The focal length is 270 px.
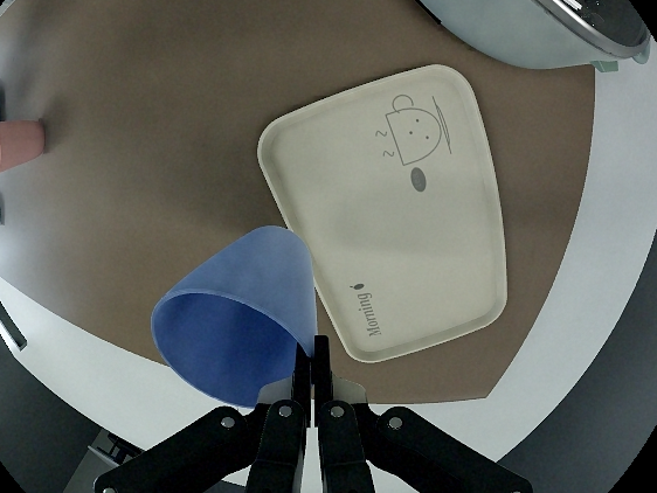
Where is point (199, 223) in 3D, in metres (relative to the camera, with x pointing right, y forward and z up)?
(-0.144, 0.276, 0.025)

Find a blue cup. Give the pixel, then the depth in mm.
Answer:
(242, 349), 160 mm

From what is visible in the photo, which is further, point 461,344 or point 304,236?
point 461,344

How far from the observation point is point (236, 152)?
24.3 cm

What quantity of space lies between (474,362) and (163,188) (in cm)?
48.5

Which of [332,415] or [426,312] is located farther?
[426,312]

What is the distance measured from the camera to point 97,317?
0.37 metres

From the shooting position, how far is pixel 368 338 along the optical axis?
0.32 m

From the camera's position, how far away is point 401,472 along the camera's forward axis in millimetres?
70

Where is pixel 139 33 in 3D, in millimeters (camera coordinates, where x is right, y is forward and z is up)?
(-216, 183, 245)

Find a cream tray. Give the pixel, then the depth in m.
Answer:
(415, 145), 0.229 m

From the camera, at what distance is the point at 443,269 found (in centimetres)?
27.9

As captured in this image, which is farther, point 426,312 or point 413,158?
point 426,312

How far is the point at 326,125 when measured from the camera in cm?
22.7

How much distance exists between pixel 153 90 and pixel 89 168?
15.6 centimetres

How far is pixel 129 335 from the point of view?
0.37m

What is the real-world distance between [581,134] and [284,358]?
0.40 meters

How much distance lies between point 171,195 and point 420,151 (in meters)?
0.27

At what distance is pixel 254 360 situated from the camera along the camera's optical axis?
0.16m
